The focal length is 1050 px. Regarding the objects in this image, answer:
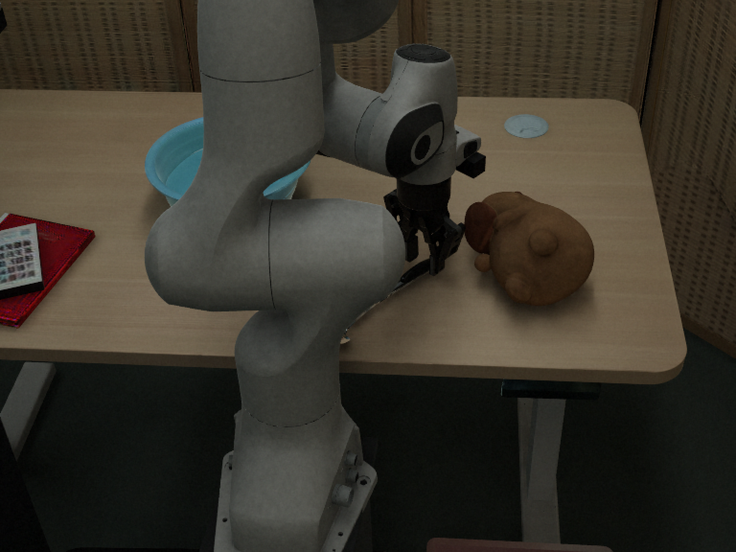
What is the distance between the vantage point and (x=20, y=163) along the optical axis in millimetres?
1800

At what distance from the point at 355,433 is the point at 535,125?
0.836 metres

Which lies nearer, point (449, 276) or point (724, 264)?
point (449, 276)

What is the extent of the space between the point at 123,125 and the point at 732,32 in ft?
3.739

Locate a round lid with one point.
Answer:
[522, 126]

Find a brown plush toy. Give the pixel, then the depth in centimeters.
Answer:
(540,275), 140.5 centimeters

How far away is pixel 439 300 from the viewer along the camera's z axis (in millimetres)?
1494

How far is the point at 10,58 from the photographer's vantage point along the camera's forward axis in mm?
2314

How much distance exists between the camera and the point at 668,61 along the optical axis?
211.0cm

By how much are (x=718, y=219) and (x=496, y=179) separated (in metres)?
0.708

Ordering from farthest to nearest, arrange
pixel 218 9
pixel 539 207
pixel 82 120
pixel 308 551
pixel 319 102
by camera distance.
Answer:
pixel 82 120 → pixel 539 207 → pixel 308 551 → pixel 319 102 → pixel 218 9

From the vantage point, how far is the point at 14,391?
2324mm

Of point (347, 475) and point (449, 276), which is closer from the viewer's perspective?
point (347, 475)

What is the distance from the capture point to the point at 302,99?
3.042 ft

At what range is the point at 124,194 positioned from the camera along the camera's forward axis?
172.1 centimetres

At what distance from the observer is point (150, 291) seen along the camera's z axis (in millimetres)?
1529

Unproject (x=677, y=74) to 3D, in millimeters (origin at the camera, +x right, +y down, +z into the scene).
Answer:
(621, -406, 2107)

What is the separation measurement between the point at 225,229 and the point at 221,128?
95 millimetres

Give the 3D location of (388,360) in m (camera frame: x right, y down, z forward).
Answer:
(0.028, 0.114, 1.404)

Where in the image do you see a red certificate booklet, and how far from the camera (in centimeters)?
(57, 260), 157.3 centimeters
